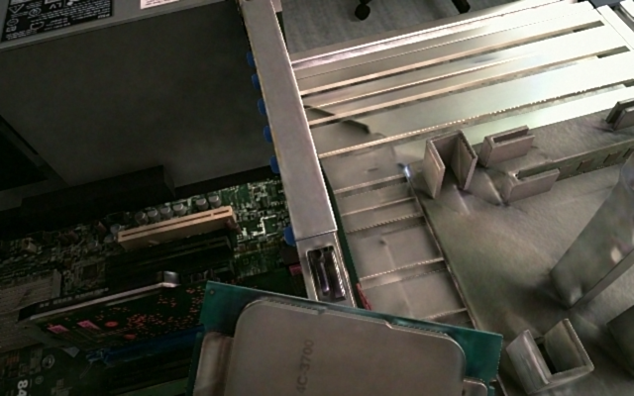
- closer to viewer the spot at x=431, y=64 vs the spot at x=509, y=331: spot at x=509, y=331
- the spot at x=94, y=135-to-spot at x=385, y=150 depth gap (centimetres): 8.2
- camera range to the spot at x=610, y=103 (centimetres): 40.4
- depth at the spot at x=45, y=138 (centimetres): 31.2
